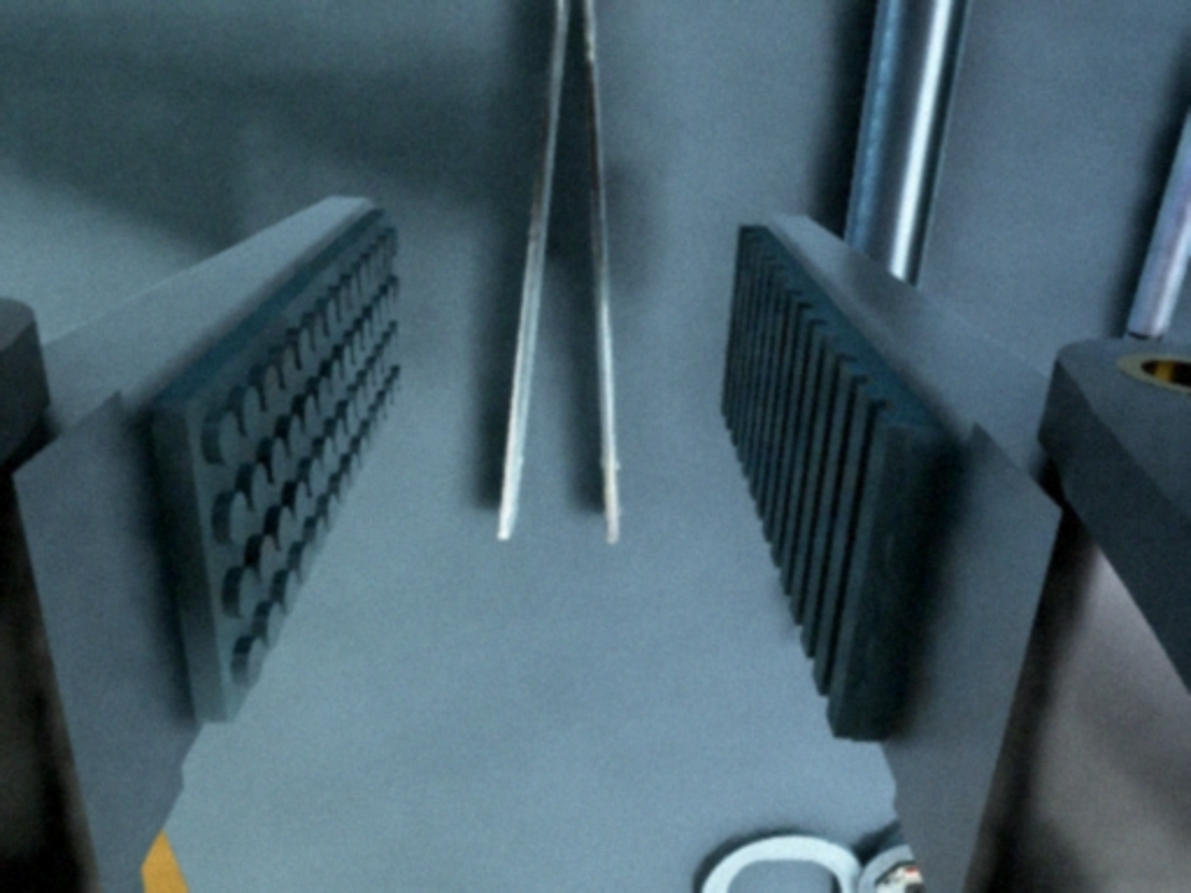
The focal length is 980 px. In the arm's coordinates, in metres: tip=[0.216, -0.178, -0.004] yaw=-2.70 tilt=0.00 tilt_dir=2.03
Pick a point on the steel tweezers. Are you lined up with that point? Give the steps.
Steel tweezers: at (522, 391)
Spot straight below the gripper: (570, 254)
Error right in the picture ~ -0.006 m
Error up in the picture ~ -0.018 m
Picture right, in the arm's axes = (cos(yaw), sin(yaw)) = (cos(-2.70), sin(-2.70)) = (-0.904, -0.427)
Picture up, in the arm's axes = (-sin(yaw), cos(yaw)) = (0.427, -0.904)
Move = error right * picture right + error up * picture up = -0.006 * (-0.904, -0.427) + (-0.018) * (0.427, -0.904) = (-0.002, 0.019) m
Target = tip + move = (0.216, -0.178) + (-0.002, 0.019) = (0.214, -0.159) m
Length of the move = sqrt((-0.002)**2 + 0.019**2) = 0.019 m
Lined up (within 0.02 m)? 0.019 < 0.02, so yes
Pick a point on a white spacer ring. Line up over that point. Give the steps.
White spacer ring: at (847, 859)
Spot straight below the gripper: (570, 254)
Error right in the picture ~ 0.055 m
Error up in the picture ~ -0.111 m
Picture right, in the arm's axes = (cos(yaw), sin(yaw)) = (cos(-2.70), sin(-2.70)) = (-0.904, -0.427)
Picture up, in the arm's axes = (-sin(yaw), cos(yaw)) = (0.427, -0.904)
Move = error right * picture right + error up * picture up = 0.055 * (-0.904, -0.427) + (-0.111) * (0.427, -0.904) = (-0.097, 0.077) m
Target = tip + move = (0.216, -0.178) + (-0.097, 0.077) = (0.119, -0.101) m
Length of the move = sqrt((-0.097)**2 + 0.077**2) = 0.124 m
Lined up before moving (within 0.02 m)? 0.124 >= 0.02, so no
